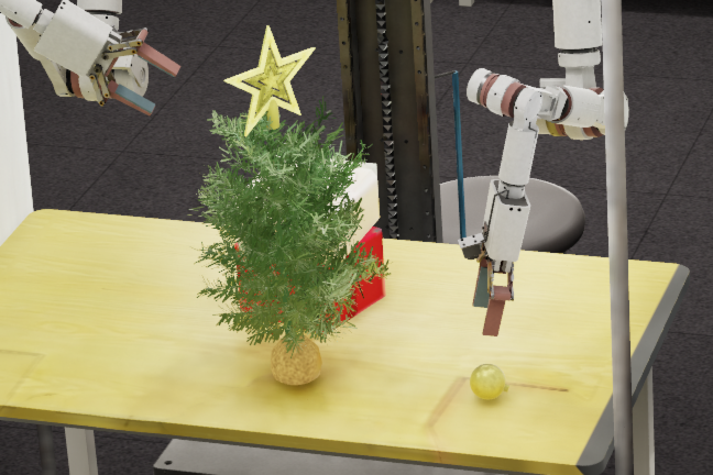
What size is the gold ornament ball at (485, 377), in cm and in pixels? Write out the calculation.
True size ≈ 4.9 cm
Opposite edges: (479, 365), (495, 398)
Size in pixels = sqrt((495 - 479)^2 + (398 - 365)^2) = 37 px
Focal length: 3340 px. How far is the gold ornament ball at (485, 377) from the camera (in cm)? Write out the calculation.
Depth = focal length * true size / size in pixels = 3340 * 4.9 / 37 = 442.3 cm
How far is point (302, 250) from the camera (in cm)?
446.9
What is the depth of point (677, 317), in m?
6.349
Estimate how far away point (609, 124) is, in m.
4.066
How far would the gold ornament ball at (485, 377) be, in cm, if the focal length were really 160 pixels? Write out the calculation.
Depth = focal length * true size / size in pixels = 160 * 4.9 / 37 = 21.2 cm
